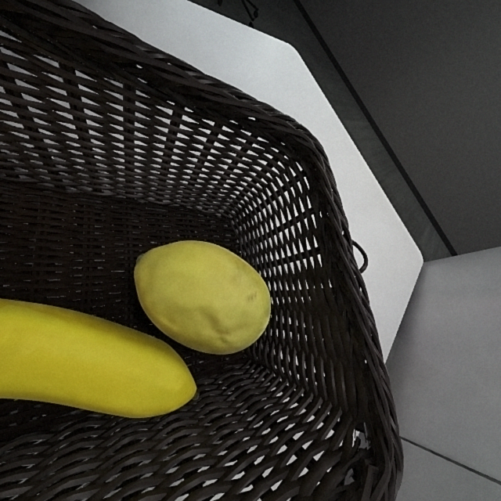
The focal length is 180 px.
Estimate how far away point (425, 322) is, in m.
0.28
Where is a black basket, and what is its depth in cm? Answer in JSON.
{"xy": [110, 51], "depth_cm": 7.0}
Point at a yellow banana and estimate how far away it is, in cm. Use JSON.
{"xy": [36, 335], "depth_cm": 7.2}
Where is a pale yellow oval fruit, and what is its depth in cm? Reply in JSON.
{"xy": [171, 286], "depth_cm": 8.4}
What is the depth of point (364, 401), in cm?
9.1
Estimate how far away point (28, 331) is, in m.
0.07
